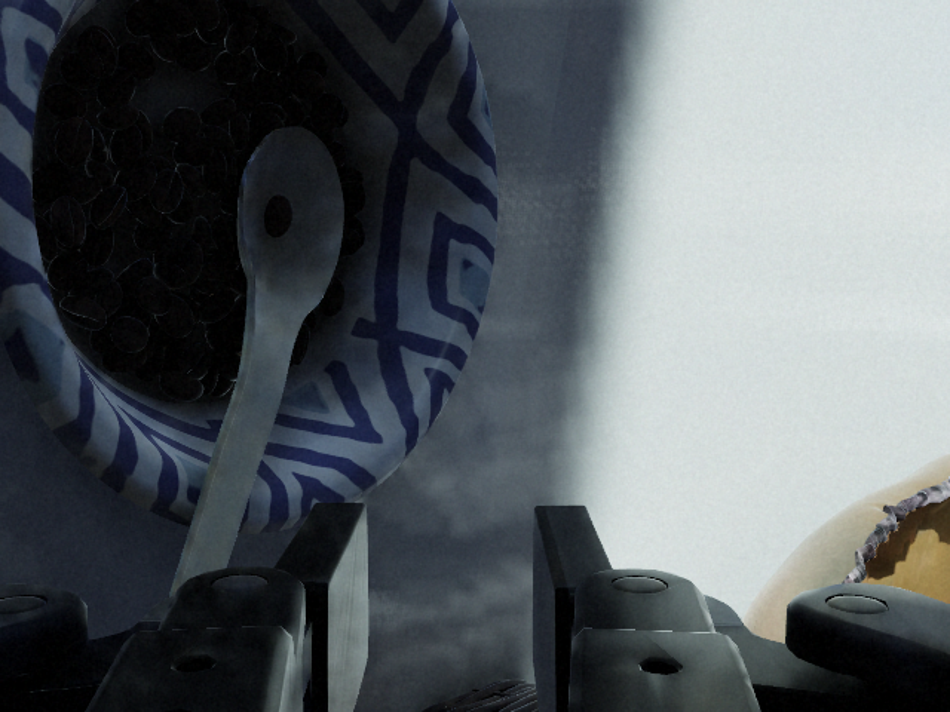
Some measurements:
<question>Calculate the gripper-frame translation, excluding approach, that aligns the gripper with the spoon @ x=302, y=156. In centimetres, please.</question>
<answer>4.0 cm left and 6.5 cm up</answer>
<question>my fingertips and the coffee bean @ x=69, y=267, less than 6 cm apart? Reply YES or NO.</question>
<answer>NO</answer>
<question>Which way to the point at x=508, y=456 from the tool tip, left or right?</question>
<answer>right</answer>
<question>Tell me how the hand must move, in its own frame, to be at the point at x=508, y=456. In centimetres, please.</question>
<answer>1.5 cm right, 2.9 cm down and 23.4 cm forward</answer>
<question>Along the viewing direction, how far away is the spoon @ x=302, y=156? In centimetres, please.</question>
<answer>28.8 cm</answer>
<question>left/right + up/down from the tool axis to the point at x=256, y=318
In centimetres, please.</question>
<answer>4.5 cm left and 2.7 cm up</answer>
